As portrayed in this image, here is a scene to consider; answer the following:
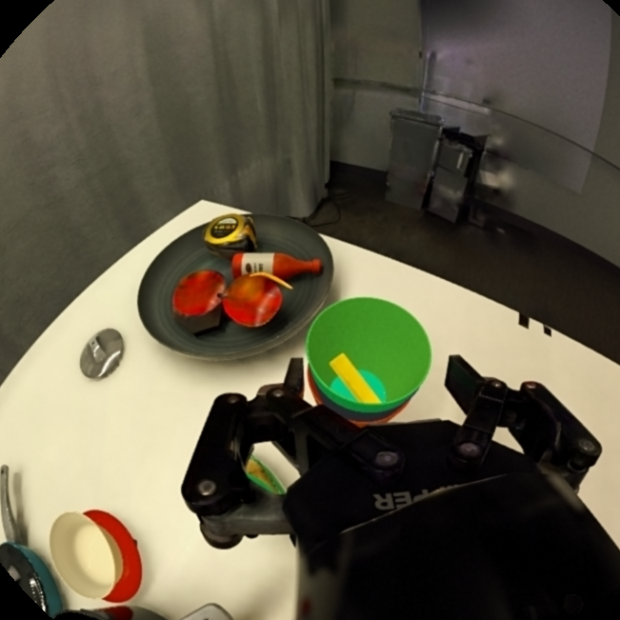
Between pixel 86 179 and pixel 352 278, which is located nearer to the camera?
pixel 352 278

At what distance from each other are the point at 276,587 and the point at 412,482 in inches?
7.90

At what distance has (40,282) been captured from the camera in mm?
558

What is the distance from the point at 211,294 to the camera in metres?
0.312

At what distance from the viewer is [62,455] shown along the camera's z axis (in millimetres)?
209

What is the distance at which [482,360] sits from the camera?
0.917ft

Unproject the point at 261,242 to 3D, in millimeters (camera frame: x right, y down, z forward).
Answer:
(-73, -100, 413)

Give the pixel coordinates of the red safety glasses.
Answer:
(190,310)

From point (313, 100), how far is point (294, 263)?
1.585 meters

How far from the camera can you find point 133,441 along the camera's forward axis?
231 mm

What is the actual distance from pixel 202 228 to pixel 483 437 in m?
0.432

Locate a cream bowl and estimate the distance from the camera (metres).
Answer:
(92,529), 0.156 metres

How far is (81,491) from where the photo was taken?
187 millimetres

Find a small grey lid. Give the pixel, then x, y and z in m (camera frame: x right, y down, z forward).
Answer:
(99, 359), at (-0.257, 0.059, 0.280)

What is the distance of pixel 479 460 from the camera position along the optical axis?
63mm

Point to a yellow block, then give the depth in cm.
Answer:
[338, 363], 21.2 cm

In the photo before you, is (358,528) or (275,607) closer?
(358,528)

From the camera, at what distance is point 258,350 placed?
0.268 m

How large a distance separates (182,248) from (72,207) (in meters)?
0.598

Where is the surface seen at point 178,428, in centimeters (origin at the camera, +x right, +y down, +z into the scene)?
(-13.0, 11.5, 24.4)

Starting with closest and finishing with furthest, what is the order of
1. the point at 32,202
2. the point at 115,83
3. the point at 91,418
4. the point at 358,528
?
the point at 358,528 < the point at 91,418 < the point at 32,202 < the point at 115,83

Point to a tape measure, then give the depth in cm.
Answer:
(235, 235), 35.8 cm
